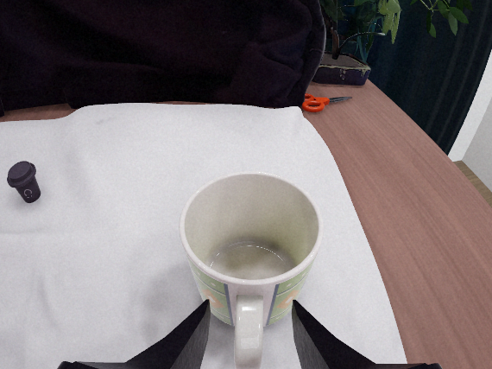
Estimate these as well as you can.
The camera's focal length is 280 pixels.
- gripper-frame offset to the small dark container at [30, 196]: left: 238 mm, then up: 14 mm, then forward: 107 mm
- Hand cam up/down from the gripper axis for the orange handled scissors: up
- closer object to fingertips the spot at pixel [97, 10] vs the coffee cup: the coffee cup
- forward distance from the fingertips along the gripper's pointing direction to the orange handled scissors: 334 mm
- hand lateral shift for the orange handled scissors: right: 110 mm
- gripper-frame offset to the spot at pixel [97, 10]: left: 231 mm, then up: 251 mm, then forward: 253 mm
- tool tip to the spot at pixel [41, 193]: 267 mm
